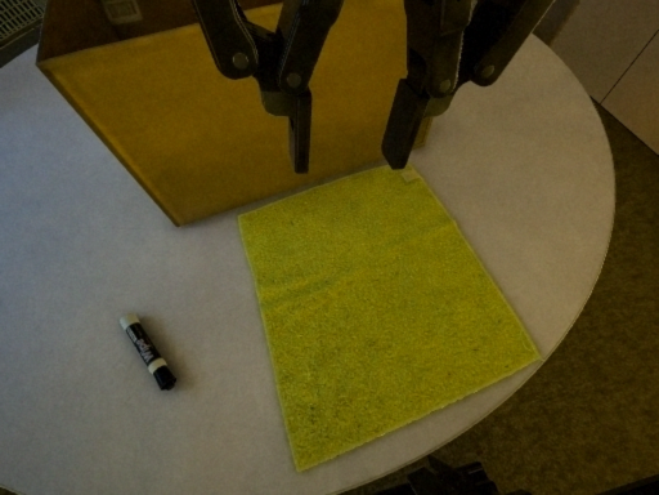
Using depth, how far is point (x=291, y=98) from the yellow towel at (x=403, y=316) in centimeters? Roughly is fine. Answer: Estimated: 34 cm.
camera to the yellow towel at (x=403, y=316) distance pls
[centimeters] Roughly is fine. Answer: About 40 cm from the camera.
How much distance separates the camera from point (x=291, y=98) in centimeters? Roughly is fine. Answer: That's 12 cm.
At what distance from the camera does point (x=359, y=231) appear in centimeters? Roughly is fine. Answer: Around 47 cm.
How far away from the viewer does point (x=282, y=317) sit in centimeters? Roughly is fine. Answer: It's roughly 41 cm from the lens.
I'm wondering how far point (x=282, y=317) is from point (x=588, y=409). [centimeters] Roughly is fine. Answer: They're about 112 cm apart.
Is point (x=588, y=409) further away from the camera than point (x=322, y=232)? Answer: yes
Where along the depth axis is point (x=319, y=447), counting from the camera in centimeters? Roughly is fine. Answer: The depth is 33 cm.
